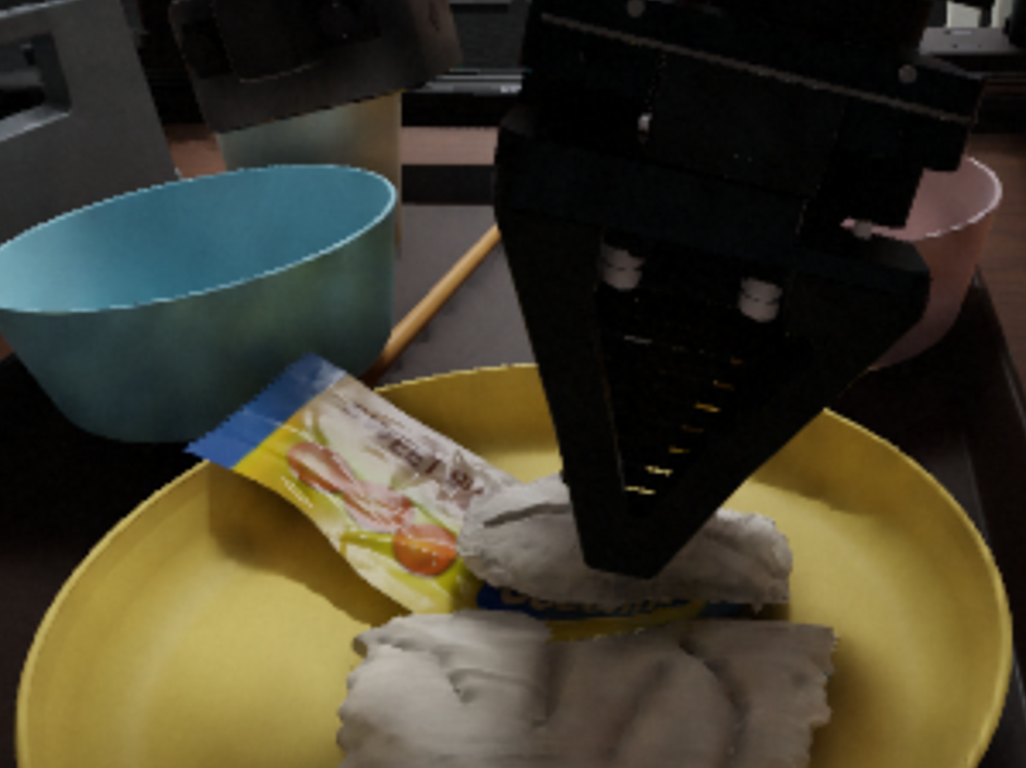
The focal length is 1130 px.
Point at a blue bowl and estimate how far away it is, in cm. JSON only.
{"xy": [183, 272], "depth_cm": 38.3}
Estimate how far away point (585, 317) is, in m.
0.173
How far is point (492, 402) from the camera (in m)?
0.306
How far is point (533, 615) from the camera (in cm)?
23.5
